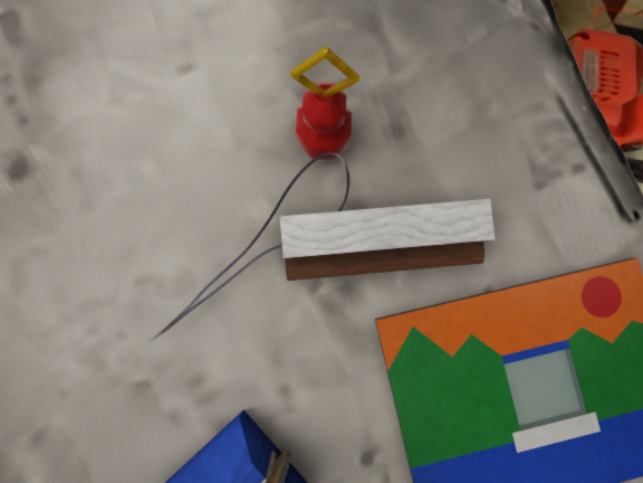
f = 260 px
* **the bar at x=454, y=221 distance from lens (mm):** 129
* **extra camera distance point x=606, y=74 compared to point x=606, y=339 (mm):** 66
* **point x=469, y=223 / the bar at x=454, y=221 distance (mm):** 7
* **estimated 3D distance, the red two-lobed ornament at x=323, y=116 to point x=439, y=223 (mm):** 76
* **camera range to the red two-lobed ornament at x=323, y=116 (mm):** 115
